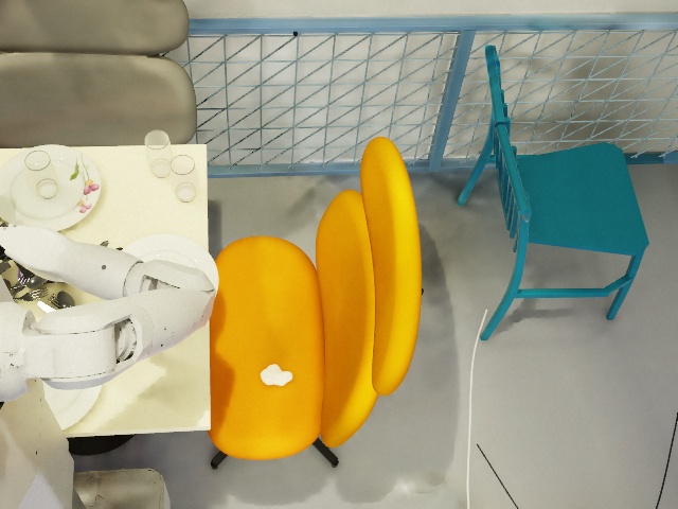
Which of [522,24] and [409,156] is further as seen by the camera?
[409,156]

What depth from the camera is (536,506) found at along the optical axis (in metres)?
2.88

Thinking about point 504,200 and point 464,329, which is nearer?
point 504,200

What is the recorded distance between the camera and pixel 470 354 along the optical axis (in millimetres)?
3124

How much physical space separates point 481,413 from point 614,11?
4.383 feet

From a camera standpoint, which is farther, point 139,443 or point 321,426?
point 139,443

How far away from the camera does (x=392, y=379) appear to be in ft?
6.51

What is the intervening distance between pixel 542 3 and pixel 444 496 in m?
1.54

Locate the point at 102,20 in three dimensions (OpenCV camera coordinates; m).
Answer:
(-0.632, -0.624, 2.502)

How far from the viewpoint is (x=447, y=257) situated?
10.861ft

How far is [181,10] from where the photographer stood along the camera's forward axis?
247.5 cm

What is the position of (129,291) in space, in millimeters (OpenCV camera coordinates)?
(-419, 73, 1878)

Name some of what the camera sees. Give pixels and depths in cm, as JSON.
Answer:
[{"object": "orange chair", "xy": [368, 338], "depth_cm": 222.1}, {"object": "crumpled white tissue", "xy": [271, 372], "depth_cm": 248.6}, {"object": "blue chair", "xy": [574, 182], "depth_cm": 297.4}]

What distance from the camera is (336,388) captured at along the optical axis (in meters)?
2.34

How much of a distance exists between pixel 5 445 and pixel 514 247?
1.71 metres

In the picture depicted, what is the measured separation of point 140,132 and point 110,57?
0.24 m

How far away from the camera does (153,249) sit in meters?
2.33

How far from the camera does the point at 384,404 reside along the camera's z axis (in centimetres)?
301.2
